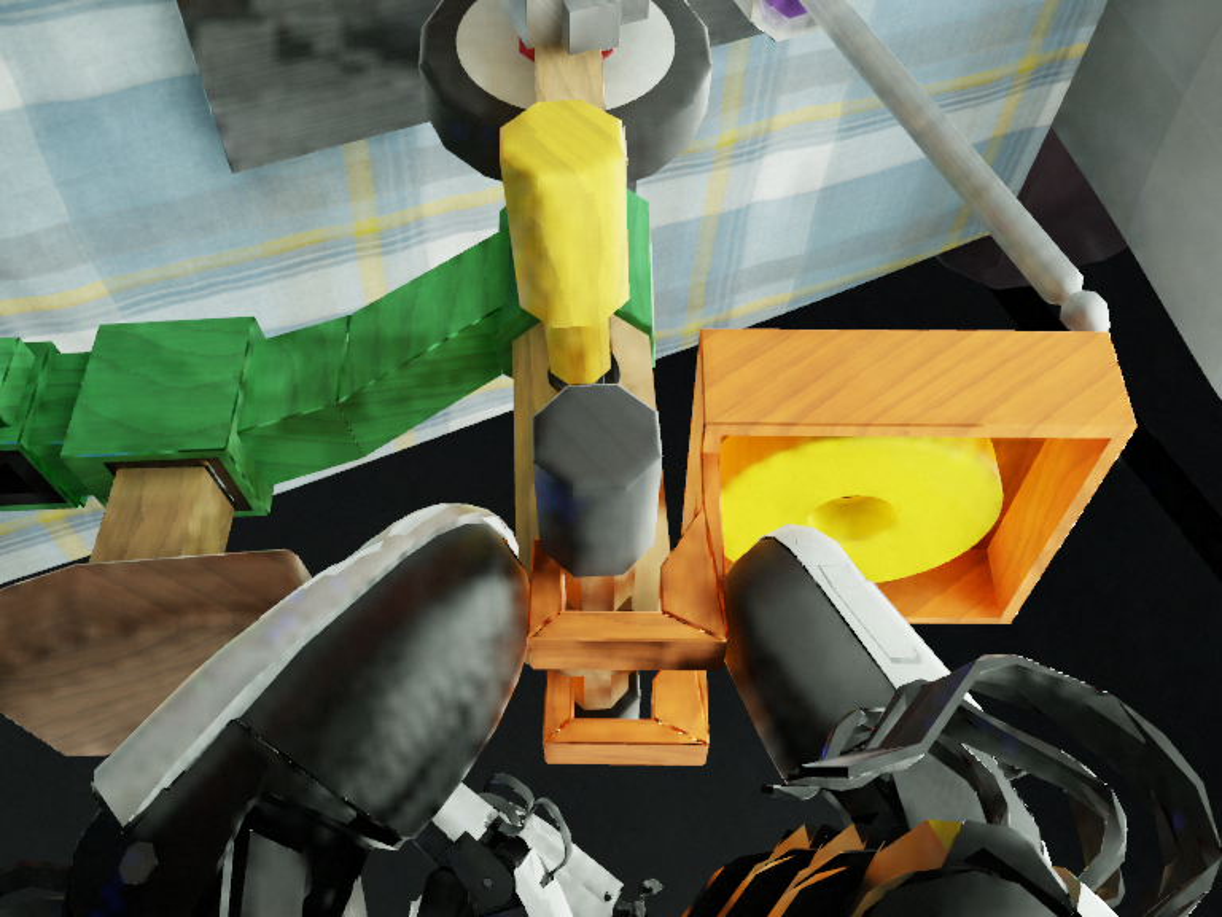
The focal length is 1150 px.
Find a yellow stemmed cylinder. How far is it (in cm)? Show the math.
Position in the image: (576, 269)
Endpoints: (510, 244), (626, 240)
Size in the image = √((626 - 510)² + (244 - 240)²) = 116 px
Actual size ≈ 1.5 cm
Distance = focal length × actual size / size in the image = 1150 × 1.5 / 116 = 14.9 cm
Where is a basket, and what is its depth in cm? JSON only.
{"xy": [1006, 390], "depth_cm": 14.9}
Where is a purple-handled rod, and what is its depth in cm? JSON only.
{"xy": [923, 131], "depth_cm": 21.8}
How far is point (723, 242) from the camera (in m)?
0.385
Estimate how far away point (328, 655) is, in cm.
12.4
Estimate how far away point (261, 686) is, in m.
0.122
